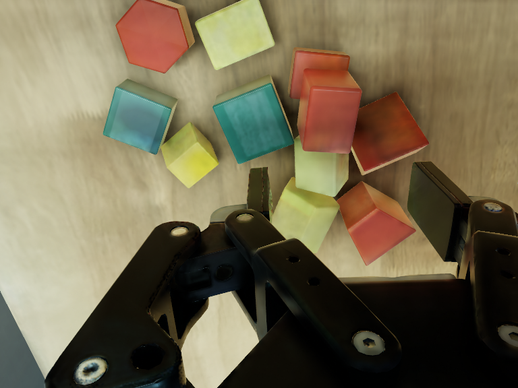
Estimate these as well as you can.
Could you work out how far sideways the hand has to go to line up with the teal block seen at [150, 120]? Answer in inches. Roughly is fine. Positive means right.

-4

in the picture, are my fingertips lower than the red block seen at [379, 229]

No

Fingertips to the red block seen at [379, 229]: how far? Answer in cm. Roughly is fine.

11

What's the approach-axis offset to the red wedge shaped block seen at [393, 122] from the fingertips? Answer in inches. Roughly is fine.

4

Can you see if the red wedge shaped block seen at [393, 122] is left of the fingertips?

No

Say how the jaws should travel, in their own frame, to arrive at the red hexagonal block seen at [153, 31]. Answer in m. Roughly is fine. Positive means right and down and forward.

(-0.09, -0.05, 0.09)

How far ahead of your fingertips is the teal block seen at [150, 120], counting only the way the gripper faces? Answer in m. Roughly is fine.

0.09

